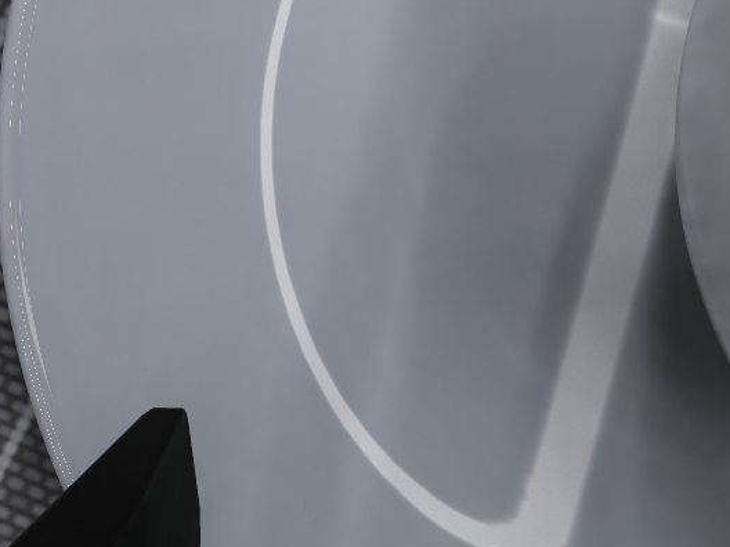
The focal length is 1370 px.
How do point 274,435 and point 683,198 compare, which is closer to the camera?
point 683,198

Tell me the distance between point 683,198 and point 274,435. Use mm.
62

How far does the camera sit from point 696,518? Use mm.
189

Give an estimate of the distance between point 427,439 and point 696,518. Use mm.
40

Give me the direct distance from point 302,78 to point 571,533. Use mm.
71

